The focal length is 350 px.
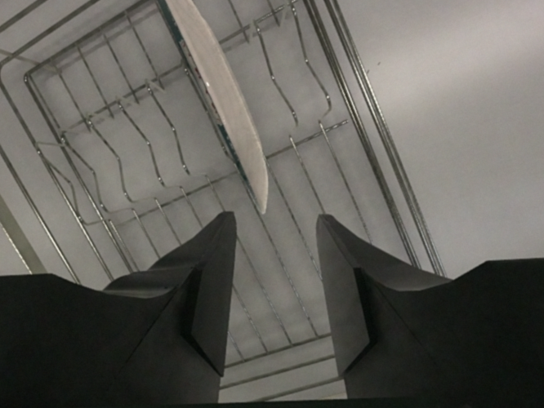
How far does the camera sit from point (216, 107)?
17.2 centimetres

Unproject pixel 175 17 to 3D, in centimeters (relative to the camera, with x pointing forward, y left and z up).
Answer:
(16.6, 4.5, 8.7)

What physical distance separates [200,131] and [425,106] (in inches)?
8.66

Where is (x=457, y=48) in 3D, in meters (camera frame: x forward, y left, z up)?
(0.301, -0.162, 0.136)

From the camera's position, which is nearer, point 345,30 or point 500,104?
point 345,30

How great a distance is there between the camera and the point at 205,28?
0.187 meters

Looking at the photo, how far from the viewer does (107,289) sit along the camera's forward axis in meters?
0.078

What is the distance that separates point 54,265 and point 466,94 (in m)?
0.490

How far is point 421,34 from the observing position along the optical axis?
0.998ft

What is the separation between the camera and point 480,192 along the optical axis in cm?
32.5

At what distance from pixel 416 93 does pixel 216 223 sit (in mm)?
264

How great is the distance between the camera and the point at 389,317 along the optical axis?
0.223 feet

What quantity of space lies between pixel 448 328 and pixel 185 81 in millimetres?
357

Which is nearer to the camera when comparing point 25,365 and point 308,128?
point 25,365

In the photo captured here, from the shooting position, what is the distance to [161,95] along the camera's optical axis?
0.363 meters

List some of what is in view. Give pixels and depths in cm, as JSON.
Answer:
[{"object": "green rimmed plate", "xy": [198, 57], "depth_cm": 16.7}, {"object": "silver wire dish rack", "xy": [66, 49], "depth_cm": 34.0}]

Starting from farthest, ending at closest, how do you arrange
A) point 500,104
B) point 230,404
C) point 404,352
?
1. point 500,104
2. point 404,352
3. point 230,404

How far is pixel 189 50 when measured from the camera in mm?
166
